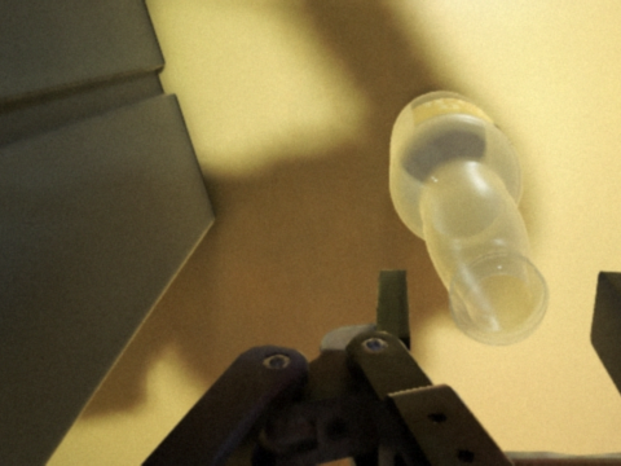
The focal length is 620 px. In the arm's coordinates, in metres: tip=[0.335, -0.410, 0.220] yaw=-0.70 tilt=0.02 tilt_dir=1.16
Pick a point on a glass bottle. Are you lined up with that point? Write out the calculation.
Glass bottle: at (446, 158)
Spot straight below the gripper: (440, 141)
Gap right in the image ≈ -0.007 m
Gap up in the image ≈ 0.018 m (measured parallel to the ground, though from here the point appears below the landing spot)
Image right, in the arm's axes = (cos(yaw), sin(yaw)) = (cos(-0.70), sin(-0.70)) = (0.765, -0.644)
Image up, in the arm's axes = (-sin(yaw), cos(yaw)) = (0.644, 0.765)
Move = gap right * image right + gap up * image up = -0.007 * (0.765, -0.644) + 0.018 * (0.644, 0.765) = (0.006, 0.018) m
New position = tip + move = (0.335, -0.410) + (0.006, 0.018) = (0.341, -0.392) m
Length of the move = sqrt(0.006^2 + 0.018^2) = 0.019 m
Lined up (within 0.02 m)? 0.019 < 0.02, so yes
